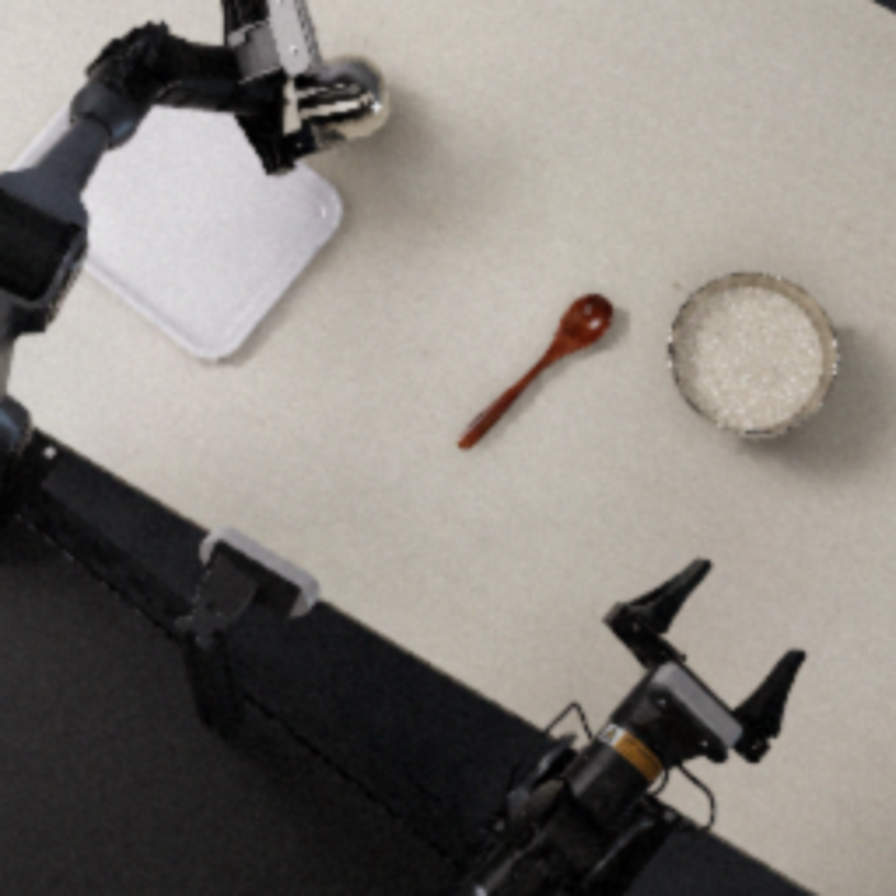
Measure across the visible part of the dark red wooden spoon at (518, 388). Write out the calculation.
Physical size ≈ 18.3 cm
Edges: (460, 447), (608, 299)
Size in pixels = √((608 − 460)² + (447 − 299)²) = 209 px
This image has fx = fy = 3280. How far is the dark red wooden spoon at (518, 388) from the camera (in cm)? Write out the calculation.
Depth = focal length × physical size ÷ size in pixels = 3280 × 18.3 ÷ 209 = 287.2 cm
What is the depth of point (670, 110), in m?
2.901
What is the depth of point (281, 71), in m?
2.769
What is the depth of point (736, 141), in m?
2.888
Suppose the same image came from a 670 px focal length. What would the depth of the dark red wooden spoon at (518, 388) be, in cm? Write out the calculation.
Depth = focal length × physical size ÷ size in pixels = 670 × 18.3 ÷ 209 = 58.7 cm
